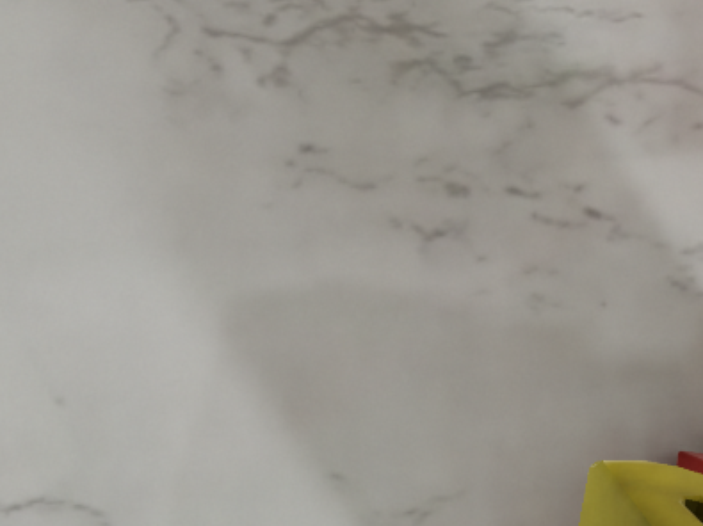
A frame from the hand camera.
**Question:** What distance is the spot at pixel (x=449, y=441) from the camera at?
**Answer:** 6.8 inches

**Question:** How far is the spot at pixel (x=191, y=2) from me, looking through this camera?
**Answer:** 6.6 inches

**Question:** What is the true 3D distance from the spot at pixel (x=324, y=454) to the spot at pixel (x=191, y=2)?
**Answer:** 2.6 inches

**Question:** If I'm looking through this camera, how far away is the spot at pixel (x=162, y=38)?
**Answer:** 6.6 inches

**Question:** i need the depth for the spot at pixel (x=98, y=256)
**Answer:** 6.5 inches

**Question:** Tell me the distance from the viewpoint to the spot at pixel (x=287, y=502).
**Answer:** 6.6 inches

